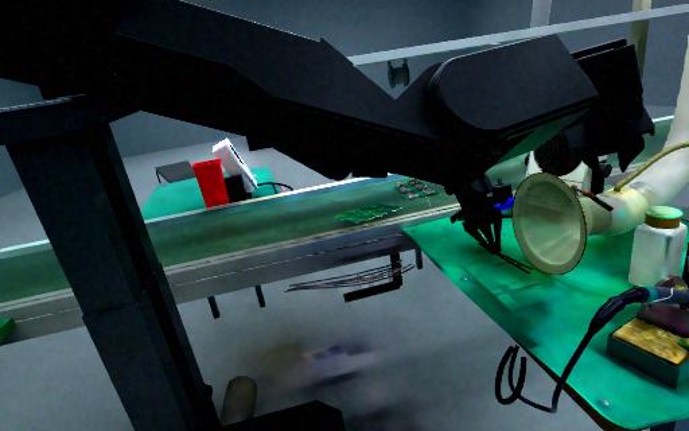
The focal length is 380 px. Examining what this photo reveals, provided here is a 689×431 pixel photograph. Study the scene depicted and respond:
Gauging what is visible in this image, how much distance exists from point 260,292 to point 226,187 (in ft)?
2.818

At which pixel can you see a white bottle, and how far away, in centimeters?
(656, 251), 58.7 centimeters

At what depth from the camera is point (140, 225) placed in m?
0.626

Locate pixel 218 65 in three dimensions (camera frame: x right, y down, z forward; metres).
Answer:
(-0.098, -0.117, 0.297)

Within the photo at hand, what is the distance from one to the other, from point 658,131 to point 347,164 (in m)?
1.441

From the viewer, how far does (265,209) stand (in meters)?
1.332

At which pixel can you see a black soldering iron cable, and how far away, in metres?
(608,306), 0.393 metres

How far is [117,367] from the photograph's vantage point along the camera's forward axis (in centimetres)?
57.2

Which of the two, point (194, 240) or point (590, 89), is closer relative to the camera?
point (590, 89)

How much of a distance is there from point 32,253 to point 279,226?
2.791 feet

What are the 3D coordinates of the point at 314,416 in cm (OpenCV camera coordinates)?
(-8.7, 57.5, 108.7)

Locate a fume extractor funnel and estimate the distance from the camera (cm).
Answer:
(542, 214), 74.5 cm

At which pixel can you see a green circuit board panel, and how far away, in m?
(373, 210), 1.108 m

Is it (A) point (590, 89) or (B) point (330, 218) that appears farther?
(B) point (330, 218)

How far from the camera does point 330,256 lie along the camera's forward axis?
0.971m

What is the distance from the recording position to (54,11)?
0.908 feet

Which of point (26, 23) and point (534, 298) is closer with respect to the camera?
point (26, 23)

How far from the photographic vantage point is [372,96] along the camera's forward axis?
1.044ft

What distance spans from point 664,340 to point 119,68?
0.660m

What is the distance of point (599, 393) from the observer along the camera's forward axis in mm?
454

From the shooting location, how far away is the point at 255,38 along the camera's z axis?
311 mm

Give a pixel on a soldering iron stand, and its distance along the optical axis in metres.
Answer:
[668, 322], 0.493 metres

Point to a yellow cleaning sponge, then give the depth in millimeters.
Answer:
[664, 344], 470 millimeters
